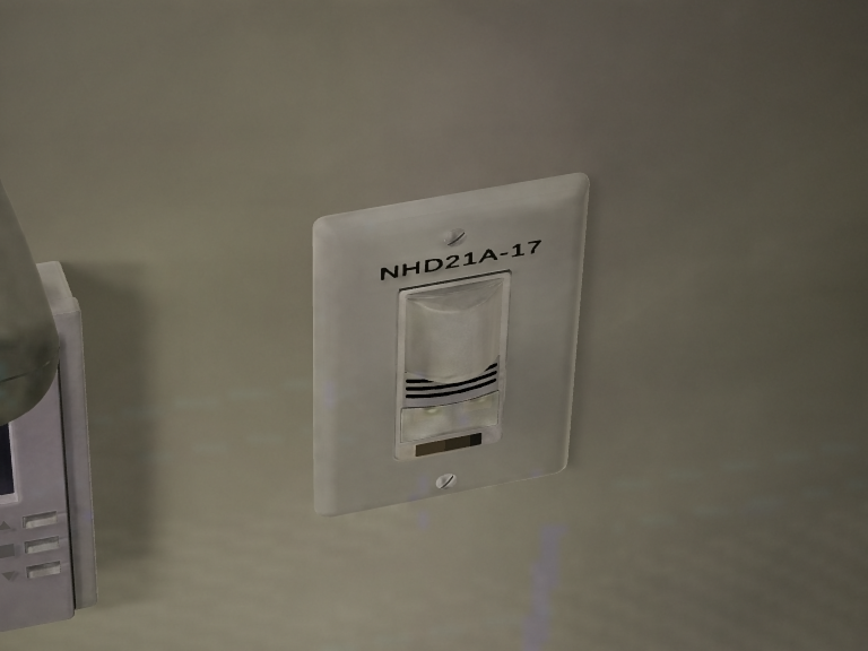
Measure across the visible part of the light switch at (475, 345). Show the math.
Real span ≈ 7.9 cm
Edge pixels: (313, 345), (576, 345)
Span in pixels = 576 - 313 = 263 px
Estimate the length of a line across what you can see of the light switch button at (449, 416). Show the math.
Real span ≈ 2.9 cm
Edge pixels: (401, 425), (498, 407)
Span in pixels = √((498 - 401)² + (425 - 407)²) = 99 px
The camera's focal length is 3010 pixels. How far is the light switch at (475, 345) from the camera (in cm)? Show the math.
Depth = focal length × real span / span in pixels = 3010 × 7.9 / 263 = 90.4 cm
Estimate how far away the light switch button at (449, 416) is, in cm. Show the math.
Depth = focal length × real span / span in pixels = 3010 × 2.9 / 99 = 88.2 cm
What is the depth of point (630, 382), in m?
0.894
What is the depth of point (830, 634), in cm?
100.7
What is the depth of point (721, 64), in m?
0.818
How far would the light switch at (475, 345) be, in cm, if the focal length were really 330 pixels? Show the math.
Depth = focal length × real span / span in pixels = 330 × 7.9 / 263 = 9.9 cm
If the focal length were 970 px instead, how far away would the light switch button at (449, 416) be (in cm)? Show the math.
Depth = focal length × real span / span in pixels = 970 × 2.9 / 99 = 28.4 cm
